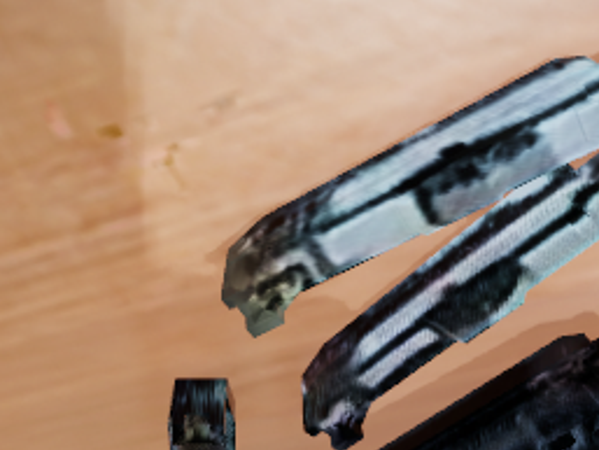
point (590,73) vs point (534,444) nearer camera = Point (590,73).
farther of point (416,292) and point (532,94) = Point (416,292).
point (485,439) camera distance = 130 millimetres.
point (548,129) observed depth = 101 millimetres.
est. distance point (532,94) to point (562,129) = 8 millimetres.
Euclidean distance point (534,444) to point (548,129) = 67 millimetres.
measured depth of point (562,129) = 102 millimetres.
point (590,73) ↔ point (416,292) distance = 48 millimetres.
